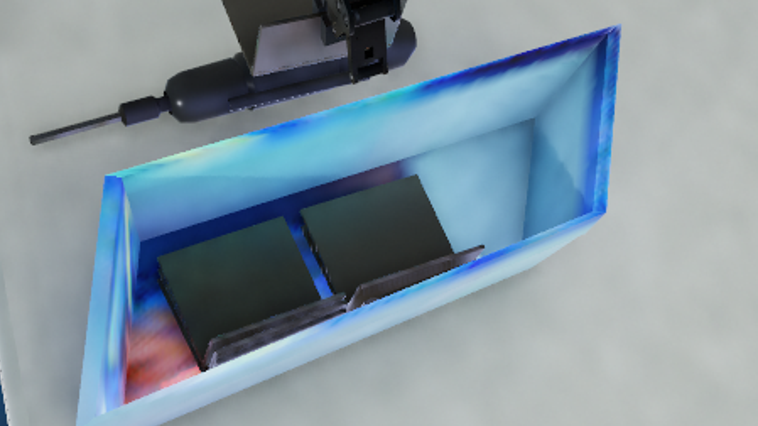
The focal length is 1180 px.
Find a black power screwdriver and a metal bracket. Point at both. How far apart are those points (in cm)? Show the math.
Black power screwdriver: at (227, 90), depth ≈ 69.1 cm
Metal bracket: at (230, 276), depth ≈ 67.2 cm
Difference across the image ≈ 11.1 cm
Depth difference = 69.1 - 67.2 = 1.9 cm
Total distance = √(difference across the image² + depth difference²) = √(11.1² + 1.9²) = 11.3 cm
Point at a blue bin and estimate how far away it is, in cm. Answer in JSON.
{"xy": [492, 161], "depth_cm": 74.1}
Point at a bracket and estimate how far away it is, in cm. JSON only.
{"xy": [287, 327], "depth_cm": 63.3}
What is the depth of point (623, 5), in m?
0.803
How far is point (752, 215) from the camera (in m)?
0.770
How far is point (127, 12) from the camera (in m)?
0.726
